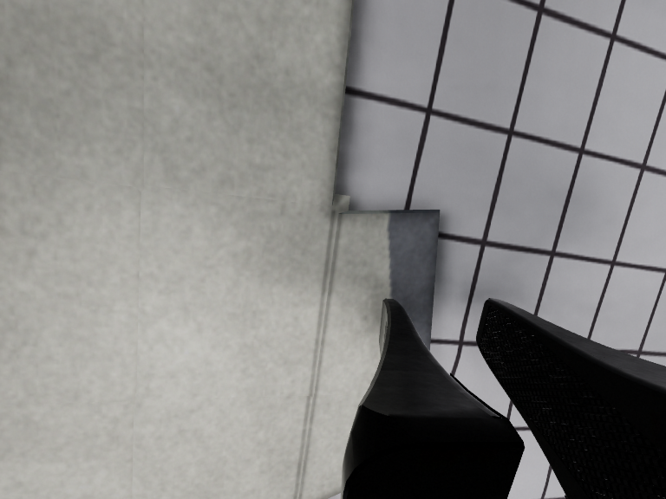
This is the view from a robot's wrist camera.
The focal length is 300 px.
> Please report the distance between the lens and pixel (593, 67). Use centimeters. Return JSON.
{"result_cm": 13.0}
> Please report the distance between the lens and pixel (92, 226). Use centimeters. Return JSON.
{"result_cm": 9.7}
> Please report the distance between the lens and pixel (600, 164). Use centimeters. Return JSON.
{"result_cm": 14.1}
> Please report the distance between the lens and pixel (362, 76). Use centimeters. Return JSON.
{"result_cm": 11.1}
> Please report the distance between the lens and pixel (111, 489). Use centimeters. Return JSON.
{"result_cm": 11.5}
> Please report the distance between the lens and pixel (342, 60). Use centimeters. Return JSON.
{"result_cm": 10.4}
